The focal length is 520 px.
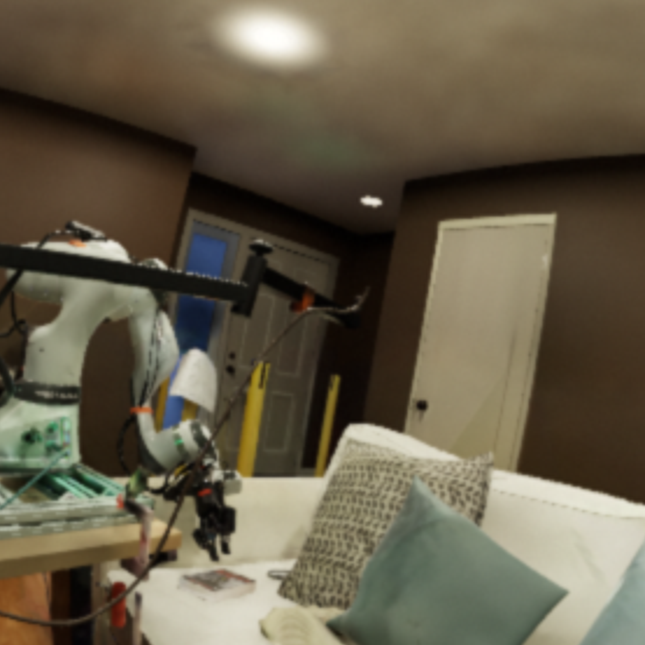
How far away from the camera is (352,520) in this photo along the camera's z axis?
110.6 cm

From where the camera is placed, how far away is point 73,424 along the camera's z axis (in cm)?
85.8

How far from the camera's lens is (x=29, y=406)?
2.630 ft

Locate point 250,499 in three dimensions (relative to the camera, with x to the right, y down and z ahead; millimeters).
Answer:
(-215, 501, 1431)

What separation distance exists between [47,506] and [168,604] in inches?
16.96

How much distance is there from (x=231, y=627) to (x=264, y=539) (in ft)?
1.688

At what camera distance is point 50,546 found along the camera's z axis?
0.592m

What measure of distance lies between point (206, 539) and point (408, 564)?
19.65 inches

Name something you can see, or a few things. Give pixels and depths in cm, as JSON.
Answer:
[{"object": "blue pillow", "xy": [450, 573], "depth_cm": 80.0}, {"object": "beige cloth", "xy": [292, 627], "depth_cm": 85.8}, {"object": "book", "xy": [208, 585], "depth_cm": 101.2}]

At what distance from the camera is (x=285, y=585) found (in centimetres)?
113.4

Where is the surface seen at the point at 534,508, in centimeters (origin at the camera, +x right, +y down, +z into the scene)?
(47.9, 41.1, 105.3)

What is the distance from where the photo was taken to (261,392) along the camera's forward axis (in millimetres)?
1906

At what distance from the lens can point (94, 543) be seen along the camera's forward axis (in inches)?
25.09

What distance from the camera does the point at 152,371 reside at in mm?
1213
